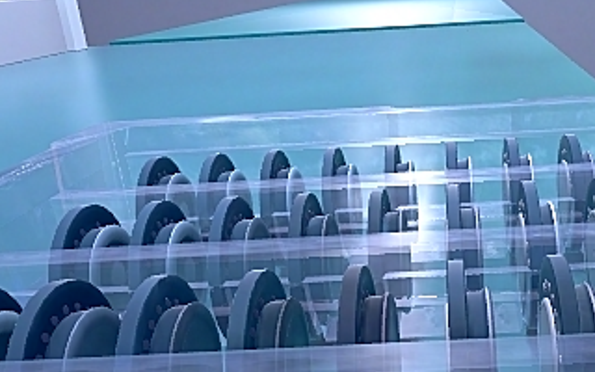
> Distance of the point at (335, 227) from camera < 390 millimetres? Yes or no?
Yes.
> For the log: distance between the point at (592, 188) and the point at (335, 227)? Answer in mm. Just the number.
71
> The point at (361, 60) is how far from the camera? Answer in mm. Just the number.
882
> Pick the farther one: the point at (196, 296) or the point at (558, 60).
point at (558, 60)
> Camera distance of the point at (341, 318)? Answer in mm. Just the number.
129
